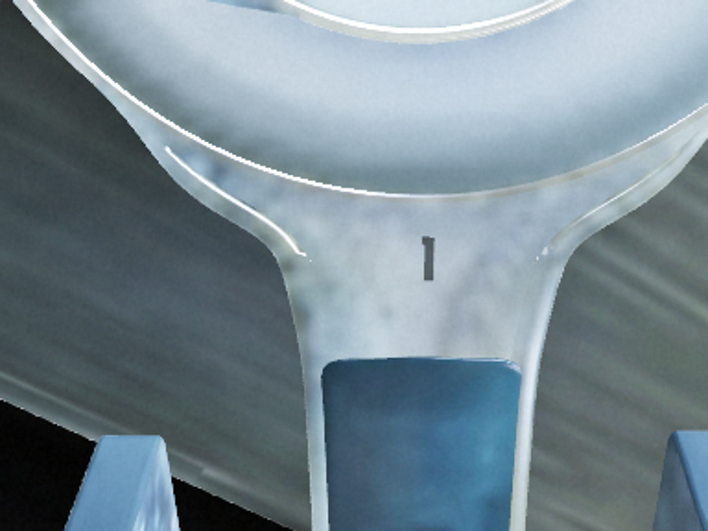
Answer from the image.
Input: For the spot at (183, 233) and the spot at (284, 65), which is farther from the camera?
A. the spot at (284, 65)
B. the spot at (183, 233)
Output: B.
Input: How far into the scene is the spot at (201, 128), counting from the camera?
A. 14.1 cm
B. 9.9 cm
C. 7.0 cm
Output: B.
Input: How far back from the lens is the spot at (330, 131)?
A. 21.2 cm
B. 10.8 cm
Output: B.
